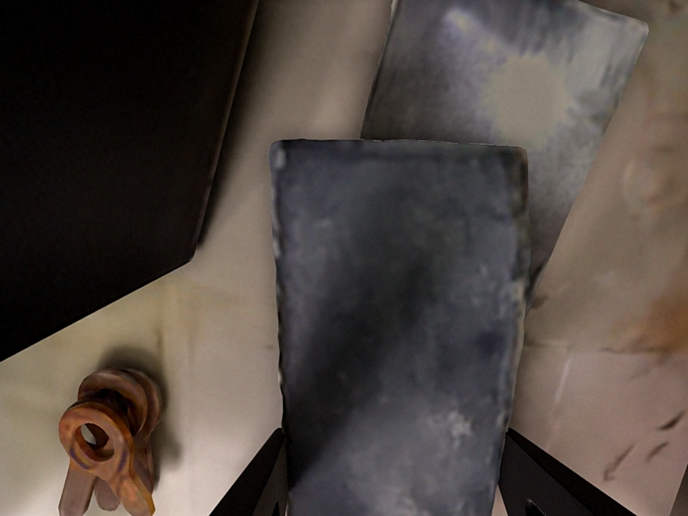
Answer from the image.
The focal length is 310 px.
Checking: how far is the point at (x=331, y=375) from the point at (x=547, y=476)? I need it in millimetres.
Roughly 48 mm
Give an estimate of the distance between the point at (x=563, y=218) and the point at (x=603, y=117). I need it in millimetres.
Roughly 26 mm
The point at (x=331, y=375) or the point at (x=95, y=236): which one is farther away from the camera?
The point at (x=331, y=375)
depth of the point at (x=246, y=9)
I need it in millimetres.
Roughly 68 mm
